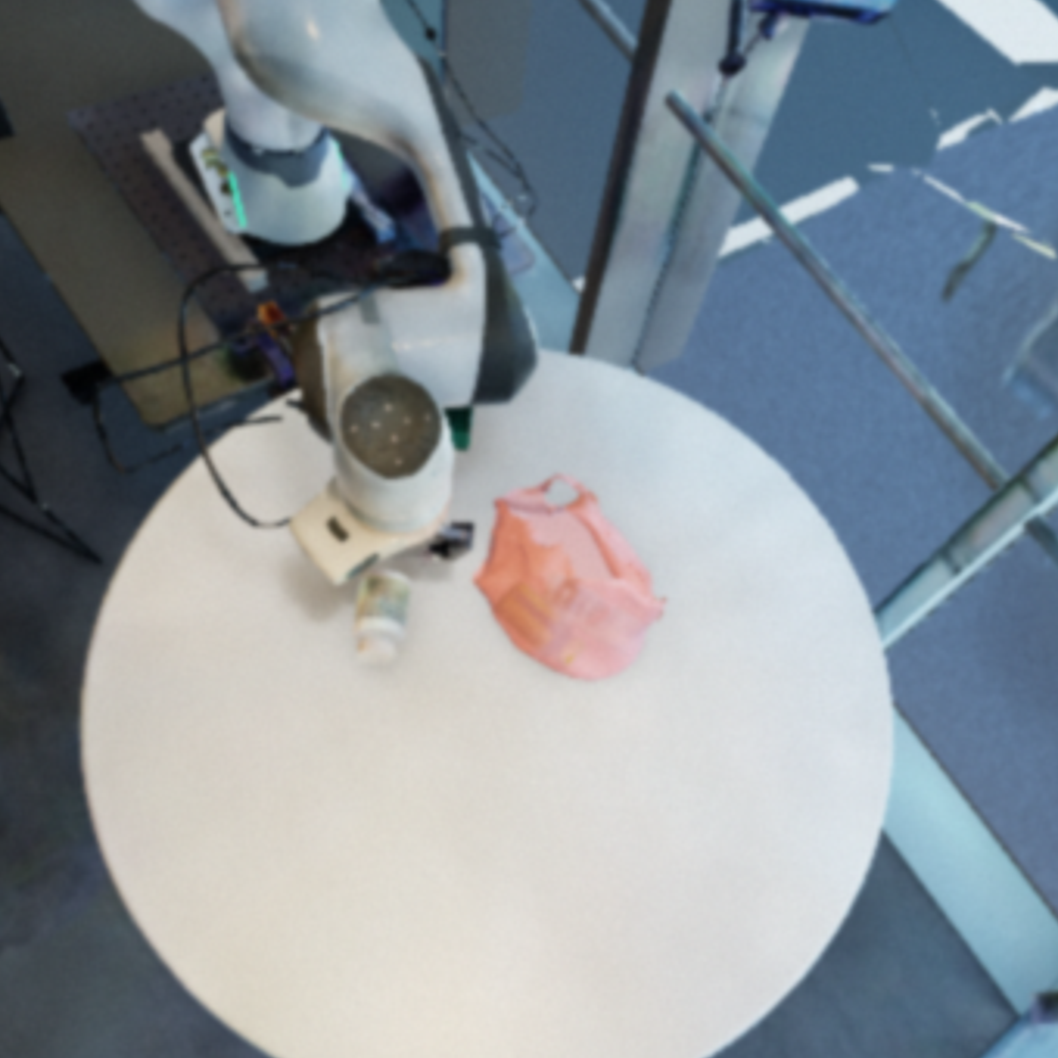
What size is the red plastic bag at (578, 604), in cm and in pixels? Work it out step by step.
Physical size ≈ 25.6 cm
Opposite edges: (503, 498), (624, 668)
Size in the image = √((624 - 503)² + (668 - 498)²) = 209 px
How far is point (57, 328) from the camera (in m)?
2.328
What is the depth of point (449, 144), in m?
0.730
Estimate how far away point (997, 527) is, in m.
1.574
